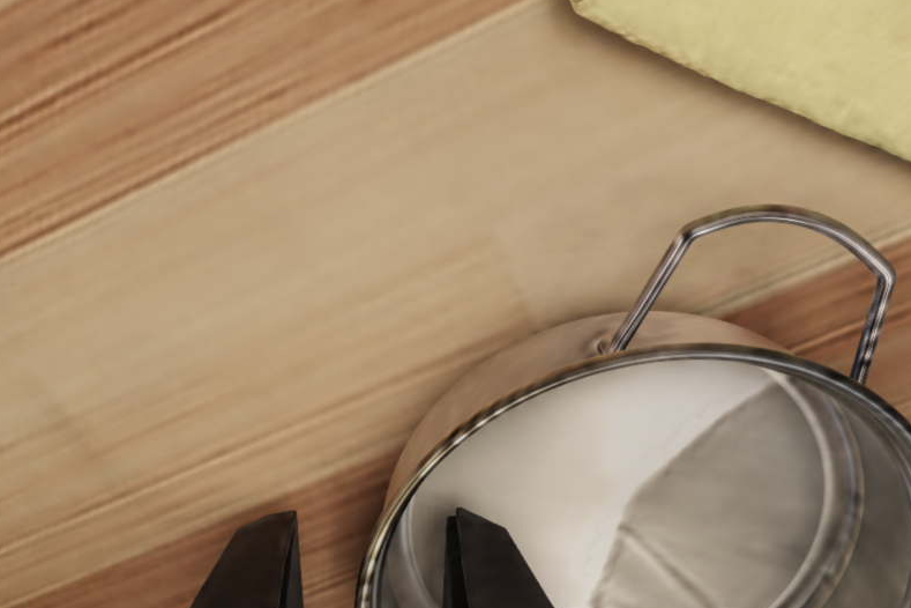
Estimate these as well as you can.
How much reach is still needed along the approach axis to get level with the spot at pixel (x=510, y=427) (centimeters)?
1 centimetre.
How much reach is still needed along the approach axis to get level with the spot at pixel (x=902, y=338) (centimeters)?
1 centimetre.
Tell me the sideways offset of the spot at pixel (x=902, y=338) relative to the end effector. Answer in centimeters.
9 centimetres to the right.
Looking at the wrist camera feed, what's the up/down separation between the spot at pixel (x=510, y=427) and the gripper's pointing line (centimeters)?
2 centimetres up.
